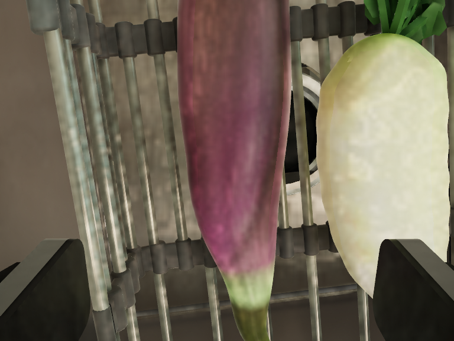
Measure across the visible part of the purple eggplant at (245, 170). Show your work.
Physical size ≈ 4.2 cm
Opposite edges: (186, 170), (283, 170)
Size in the image = 283 - 186 = 97 px
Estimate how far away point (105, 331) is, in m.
0.136
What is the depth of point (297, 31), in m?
0.185
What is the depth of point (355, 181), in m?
0.152
